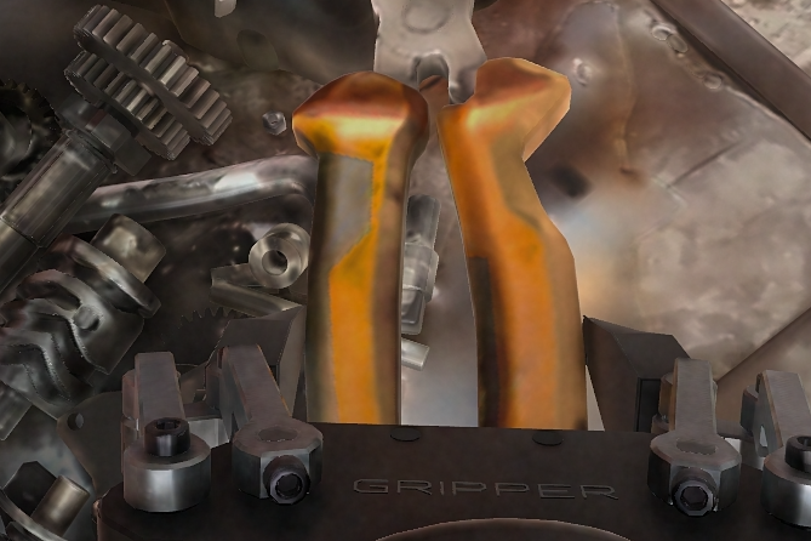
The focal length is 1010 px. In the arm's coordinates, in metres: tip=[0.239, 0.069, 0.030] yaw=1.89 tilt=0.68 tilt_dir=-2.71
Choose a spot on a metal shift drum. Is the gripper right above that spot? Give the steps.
Metal shift drum: at (104, 290)
Spot straight below the gripper: (453, 431)
Offset right in the image ~ -0.110 m
Offset up in the image ~ 0.037 m
Image right, in the arm's axes = (cos(yaw), sin(yaw)) = (cos(1.89), sin(1.89)) = (-0.314, 0.949)
Image up, in the arm's axes = (-sin(yaw), cos(yaw)) = (-0.949, -0.314)
Move = offset right * image right + offset up * image up = -0.110 * (-0.314, 0.949) + 0.037 * (-0.949, -0.314) = (-0.001, -0.116) m
Target = tip + move = (0.239, 0.069) + (-0.001, -0.116) = (0.238, -0.047) m
Length of the move = sqrt((-0.001)**2 + (-0.116)**2) = 0.116 m
Lined up (within 0.02 m)? 0.116 >= 0.02, so no
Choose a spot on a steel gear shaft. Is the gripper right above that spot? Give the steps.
Steel gear shaft: at (161, 119)
Spot straight below the gripper: (453, 431)
Offset right in the image ~ -0.099 m
Offset up in the image ~ 0.097 m
Image right, in the arm's axes = (cos(yaw), sin(yaw)) = (cos(1.89), sin(1.89)) = (-0.314, 0.949)
Image up, in the arm's axes = (-sin(yaw), cos(yaw)) = (-0.949, -0.314)
Move = offset right * image right + offset up * image up = -0.099 * (-0.314, 0.949) + 0.097 * (-0.949, -0.314) = (-0.061, -0.124) m
Target = tip + move = (0.239, 0.069) + (-0.061, -0.124) = (0.178, -0.055) m
Length of the move = sqrt((-0.061)**2 + (-0.124)**2) = 0.138 m
Lined up (within 0.02 m)? 0.138 >= 0.02, so no
